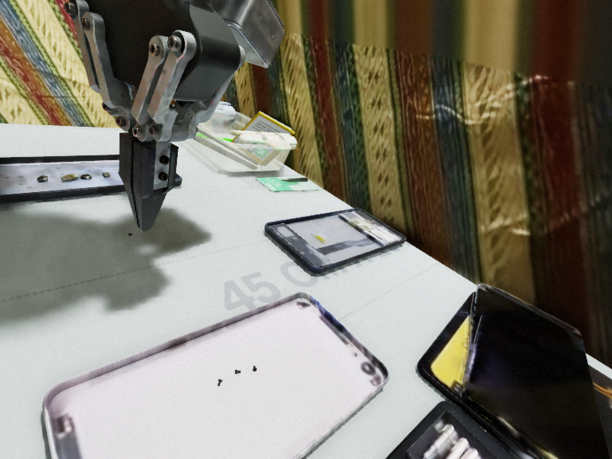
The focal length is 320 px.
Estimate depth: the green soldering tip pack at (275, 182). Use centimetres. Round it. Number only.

40

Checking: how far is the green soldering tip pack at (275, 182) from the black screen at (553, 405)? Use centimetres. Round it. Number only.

32

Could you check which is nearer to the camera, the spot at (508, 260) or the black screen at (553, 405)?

black screen at (553, 405)

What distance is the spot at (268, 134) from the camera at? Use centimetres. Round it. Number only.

39

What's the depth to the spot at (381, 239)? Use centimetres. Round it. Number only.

34

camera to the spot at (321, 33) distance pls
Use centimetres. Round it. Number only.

41

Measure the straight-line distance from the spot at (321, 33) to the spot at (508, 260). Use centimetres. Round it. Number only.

34

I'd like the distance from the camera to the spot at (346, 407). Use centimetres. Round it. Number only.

16

